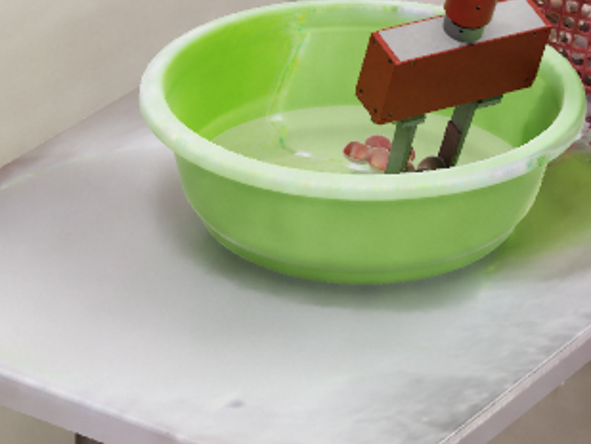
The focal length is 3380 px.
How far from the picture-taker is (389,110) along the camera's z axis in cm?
291.2

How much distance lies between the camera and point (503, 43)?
292.7 cm

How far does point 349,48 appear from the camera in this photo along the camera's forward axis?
3147 mm

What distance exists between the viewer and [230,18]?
10.176 ft

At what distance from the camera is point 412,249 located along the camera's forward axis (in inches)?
113.26

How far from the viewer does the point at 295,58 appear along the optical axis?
10.297 feet
